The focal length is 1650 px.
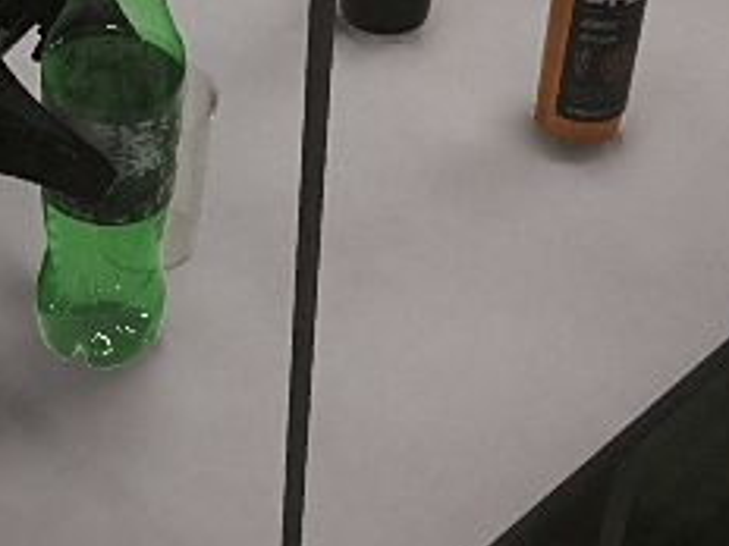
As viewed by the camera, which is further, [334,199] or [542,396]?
[334,199]

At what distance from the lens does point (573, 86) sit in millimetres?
929

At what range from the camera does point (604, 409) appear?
0.799m

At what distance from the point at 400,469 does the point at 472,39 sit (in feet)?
1.198

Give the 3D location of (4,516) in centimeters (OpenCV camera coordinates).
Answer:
(-15.7, 10.6, 73.0)

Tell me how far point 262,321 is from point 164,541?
145mm

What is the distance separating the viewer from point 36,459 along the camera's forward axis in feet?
2.476

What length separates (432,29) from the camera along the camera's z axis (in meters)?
1.041

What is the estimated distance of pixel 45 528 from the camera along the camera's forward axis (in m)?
0.726

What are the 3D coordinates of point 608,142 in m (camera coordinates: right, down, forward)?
(0.143, -0.076, 0.961)

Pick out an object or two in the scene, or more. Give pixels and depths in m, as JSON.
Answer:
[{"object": "green soda bottle", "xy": [117, 73], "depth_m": 0.670}, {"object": "orange juice bottle", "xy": [595, 98], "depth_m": 0.932}]

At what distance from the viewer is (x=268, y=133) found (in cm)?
94.8

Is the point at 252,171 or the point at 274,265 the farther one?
the point at 252,171

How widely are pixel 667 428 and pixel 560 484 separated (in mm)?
1097

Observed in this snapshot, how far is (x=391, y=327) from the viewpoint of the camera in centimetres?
83.3

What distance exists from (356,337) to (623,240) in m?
0.168

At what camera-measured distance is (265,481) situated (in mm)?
753
